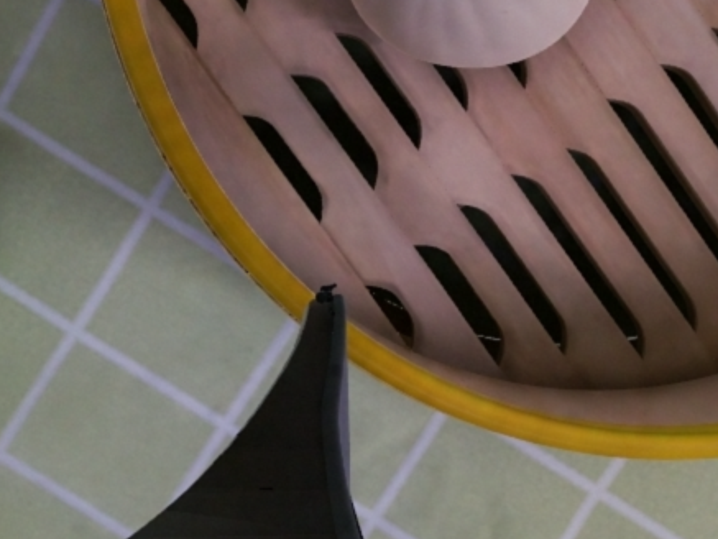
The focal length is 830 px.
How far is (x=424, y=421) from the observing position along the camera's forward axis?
0.225m

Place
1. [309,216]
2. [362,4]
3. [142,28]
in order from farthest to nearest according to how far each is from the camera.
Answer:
1. [309,216]
2. [362,4]
3. [142,28]

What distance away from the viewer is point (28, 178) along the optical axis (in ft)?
0.686

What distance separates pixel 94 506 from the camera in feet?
0.720

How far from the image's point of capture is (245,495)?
0.223 ft

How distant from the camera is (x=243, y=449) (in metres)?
0.077

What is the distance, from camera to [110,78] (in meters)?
0.206

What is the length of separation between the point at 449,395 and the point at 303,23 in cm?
8.9

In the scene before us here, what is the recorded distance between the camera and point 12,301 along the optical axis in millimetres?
213

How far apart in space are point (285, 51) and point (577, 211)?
0.250ft

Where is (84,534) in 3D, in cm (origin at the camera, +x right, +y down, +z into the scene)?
(-7.4, 7.1, 22.1)

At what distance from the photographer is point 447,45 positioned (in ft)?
0.531

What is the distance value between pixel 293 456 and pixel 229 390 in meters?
0.149

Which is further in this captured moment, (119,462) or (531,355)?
(119,462)

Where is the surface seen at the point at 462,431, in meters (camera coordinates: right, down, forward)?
(0.027, 0.043, 0.226)

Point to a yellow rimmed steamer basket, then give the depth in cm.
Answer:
[592, 382], 19.9 cm

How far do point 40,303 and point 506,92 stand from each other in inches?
5.11

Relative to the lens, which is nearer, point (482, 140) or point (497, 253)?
point (482, 140)
